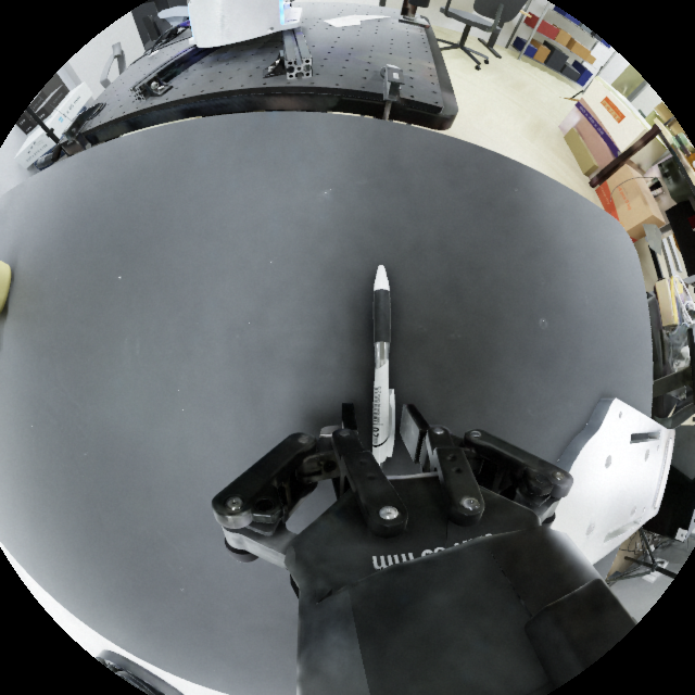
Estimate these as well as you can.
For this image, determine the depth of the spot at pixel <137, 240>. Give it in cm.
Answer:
approximately 18.4 cm
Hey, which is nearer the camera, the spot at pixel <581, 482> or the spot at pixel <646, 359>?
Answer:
the spot at pixel <581, 482>
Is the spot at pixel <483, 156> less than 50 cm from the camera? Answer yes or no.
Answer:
yes
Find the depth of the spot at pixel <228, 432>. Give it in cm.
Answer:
approximately 16.8 cm
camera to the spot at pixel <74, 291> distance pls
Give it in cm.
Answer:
approximately 17.3 cm
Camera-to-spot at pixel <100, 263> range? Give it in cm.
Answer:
approximately 17.9 cm
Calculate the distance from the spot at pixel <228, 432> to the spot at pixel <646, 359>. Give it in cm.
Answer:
approximately 45.8 cm
